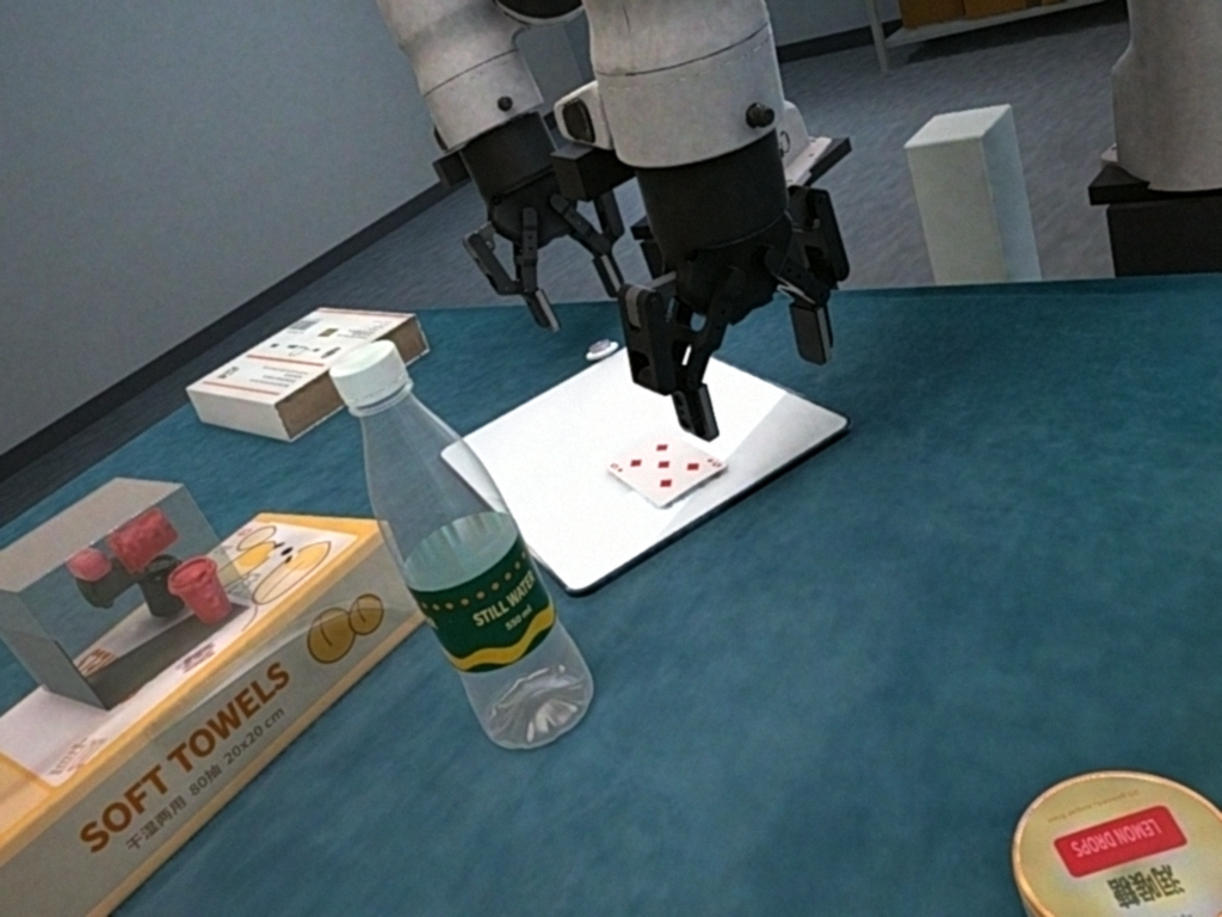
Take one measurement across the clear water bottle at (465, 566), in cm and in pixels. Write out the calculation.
Real size ~ 6.0 cm
Edges: (410, 594), (523, 537)
Size in pixels = sqrt((523 - 410)**2 + (594 - 537)**2) = 127 px
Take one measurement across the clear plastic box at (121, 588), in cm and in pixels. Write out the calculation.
Real size ~ 13.4 cm
Edges: (15, 656), (213, 530)
Size in pixels = sqrt((213 - 15)**2 + (656 - 530)**2) = 235 px
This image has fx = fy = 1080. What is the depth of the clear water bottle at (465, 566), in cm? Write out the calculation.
Distance from the camera = focal length * real size / size in pixels = 1080 * 6.0 / 127 = 51.0 cm
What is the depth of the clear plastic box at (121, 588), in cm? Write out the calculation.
Distance from the camera = focal length * real size / size in pixels = 1080 * 13.4 / 235 = 61.6 cm
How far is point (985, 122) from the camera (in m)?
1.034
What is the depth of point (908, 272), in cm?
262.7
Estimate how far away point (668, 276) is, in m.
0.569
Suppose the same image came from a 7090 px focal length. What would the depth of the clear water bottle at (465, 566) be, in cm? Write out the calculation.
Distance from the camera = focal length * real size / size in pixels = 7090 * 6.0 / 127 = 335.0 cm
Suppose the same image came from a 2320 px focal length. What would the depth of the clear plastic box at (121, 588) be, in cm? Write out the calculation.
Distance from the camera = focal length * real size / size in pixels = 2320 * 13.4 / 235 = 132.3 cm
